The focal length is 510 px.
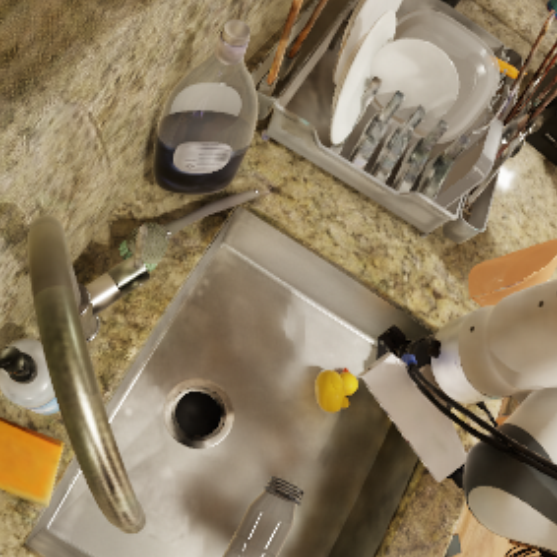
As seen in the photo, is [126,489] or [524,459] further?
[524,459]

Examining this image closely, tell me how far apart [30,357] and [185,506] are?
15.03 inches

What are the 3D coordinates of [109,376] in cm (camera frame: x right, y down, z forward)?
(-19.5, 11.4, 55.8)

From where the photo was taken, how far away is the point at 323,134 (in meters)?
0.73

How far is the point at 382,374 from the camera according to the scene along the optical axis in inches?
17.96

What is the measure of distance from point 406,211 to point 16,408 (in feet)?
1.88

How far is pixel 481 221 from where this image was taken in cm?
68.8

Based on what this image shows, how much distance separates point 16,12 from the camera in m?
0.22

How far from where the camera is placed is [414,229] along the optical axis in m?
0.75

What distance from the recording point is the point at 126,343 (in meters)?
0.58

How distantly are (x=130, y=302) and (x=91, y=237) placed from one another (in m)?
0.09

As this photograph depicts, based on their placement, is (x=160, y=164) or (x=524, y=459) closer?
(x=524, y=459)

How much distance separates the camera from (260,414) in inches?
29.63

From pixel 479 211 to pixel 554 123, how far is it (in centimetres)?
31.6

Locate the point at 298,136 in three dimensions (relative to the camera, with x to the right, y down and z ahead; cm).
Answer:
(2.6, -19.4, 67.7)

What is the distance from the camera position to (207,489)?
0.69 m

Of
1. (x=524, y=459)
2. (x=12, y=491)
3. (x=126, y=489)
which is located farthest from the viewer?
(x=12, y=491)
